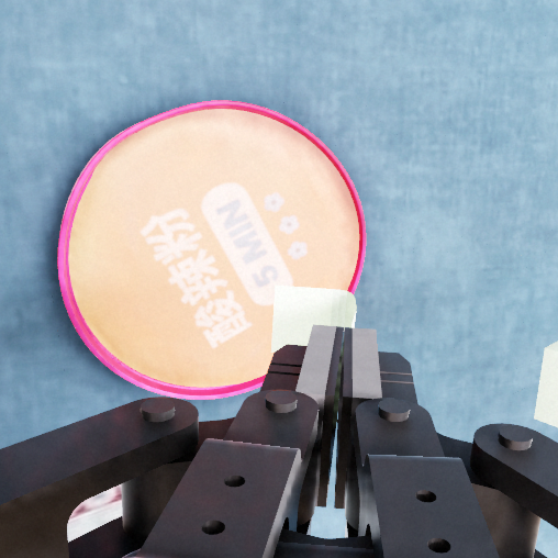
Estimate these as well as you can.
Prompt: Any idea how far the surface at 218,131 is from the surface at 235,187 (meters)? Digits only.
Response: 0.02

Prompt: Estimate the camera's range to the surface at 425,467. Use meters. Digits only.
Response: 0.09

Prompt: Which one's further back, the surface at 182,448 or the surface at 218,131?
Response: surface at 218,131

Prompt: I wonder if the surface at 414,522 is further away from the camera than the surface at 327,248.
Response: No

